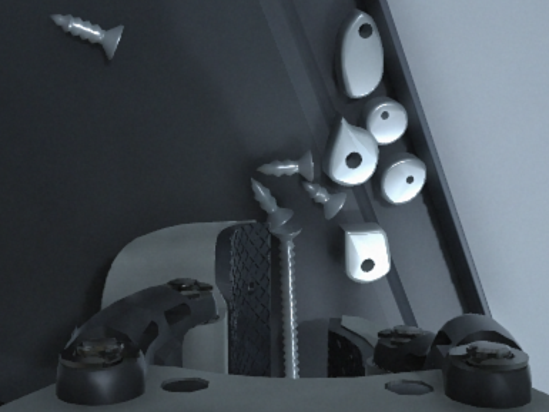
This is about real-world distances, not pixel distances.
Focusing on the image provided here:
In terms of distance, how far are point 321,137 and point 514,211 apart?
56 millimetres

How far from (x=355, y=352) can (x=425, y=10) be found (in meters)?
0.073

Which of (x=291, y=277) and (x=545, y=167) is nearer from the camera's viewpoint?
(x=291, y=277)

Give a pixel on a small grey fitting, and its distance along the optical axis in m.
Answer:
(374,253), 0.187 m

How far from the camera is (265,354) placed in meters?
0.165

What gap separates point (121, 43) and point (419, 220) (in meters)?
0.075

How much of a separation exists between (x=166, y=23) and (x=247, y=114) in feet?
0.076

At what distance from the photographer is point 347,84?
0.176 meters

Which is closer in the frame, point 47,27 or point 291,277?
point 47,27

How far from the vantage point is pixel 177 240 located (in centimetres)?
14.8

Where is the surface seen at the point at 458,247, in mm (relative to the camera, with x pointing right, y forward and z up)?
(40, 194, -9)

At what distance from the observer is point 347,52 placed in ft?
0.570

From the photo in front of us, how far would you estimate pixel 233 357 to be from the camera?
151 millimetres

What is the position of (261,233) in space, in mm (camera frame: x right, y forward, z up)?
(-2, 162, -5)

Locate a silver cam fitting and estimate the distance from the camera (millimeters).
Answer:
(352, 57), 174 millimeters

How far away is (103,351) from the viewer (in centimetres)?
10.0

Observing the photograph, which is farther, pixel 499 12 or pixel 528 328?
pixel 528 328

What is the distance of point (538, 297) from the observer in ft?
0.718

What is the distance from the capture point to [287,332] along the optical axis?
190mm

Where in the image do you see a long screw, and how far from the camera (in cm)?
(283, 234), 17.9 cm
